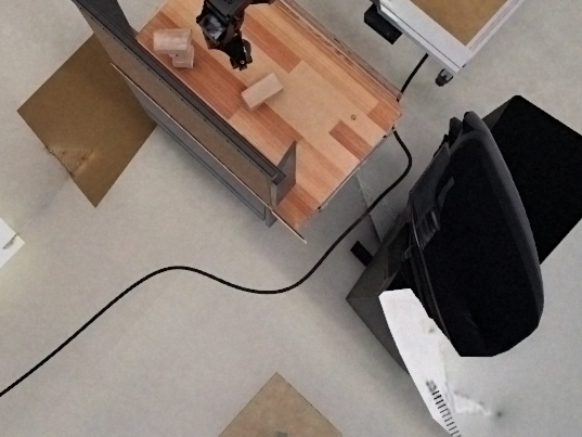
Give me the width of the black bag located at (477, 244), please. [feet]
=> Around 0.8 ft.
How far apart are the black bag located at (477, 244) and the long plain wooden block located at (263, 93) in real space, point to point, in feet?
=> Around 1.2 ft.
